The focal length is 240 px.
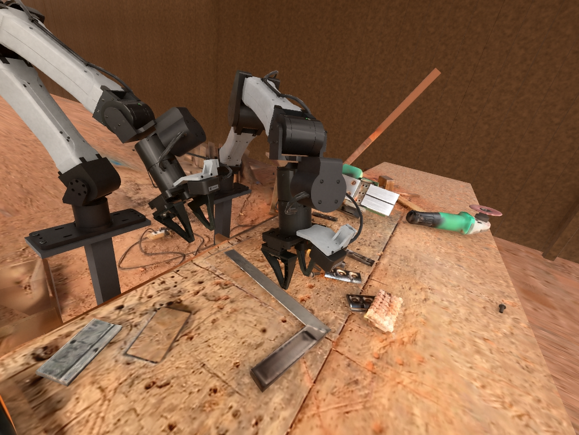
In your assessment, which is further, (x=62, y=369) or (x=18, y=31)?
(x=18, y=31)

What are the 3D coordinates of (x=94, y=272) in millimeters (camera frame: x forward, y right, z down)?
(582, -465, 131)

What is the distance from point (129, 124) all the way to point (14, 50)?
20.4cm

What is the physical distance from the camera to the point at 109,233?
548mm

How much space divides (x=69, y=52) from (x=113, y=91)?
89 millimetres

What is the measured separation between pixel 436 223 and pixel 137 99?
97.5 centimetres

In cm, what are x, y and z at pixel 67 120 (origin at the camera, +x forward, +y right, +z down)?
(47.5, -43.1, -18.8)

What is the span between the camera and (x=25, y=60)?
17.32 inches

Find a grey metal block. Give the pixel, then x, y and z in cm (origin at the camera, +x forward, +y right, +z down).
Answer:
[71, 353], at (31.7, -28.3, 17.6)

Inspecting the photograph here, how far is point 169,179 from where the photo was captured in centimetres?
45.4

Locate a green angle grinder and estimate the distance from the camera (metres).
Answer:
[480, 224], 0.893 metres

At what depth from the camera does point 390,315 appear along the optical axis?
1.478 ft

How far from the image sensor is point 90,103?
41.2 cm

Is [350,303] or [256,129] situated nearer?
[350,303]

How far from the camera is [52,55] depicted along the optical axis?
15.50 inches

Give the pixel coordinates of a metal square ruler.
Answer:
(279, 364)

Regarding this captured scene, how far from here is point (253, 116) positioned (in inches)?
21.99

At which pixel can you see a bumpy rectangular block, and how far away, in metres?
(381, 317), 0.442 metres

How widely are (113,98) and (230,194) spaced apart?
0.474 metres

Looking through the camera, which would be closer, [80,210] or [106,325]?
[106,325]

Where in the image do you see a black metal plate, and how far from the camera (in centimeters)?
(362, 301), 49.7 centimeters

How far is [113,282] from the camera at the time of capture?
2.025 ft
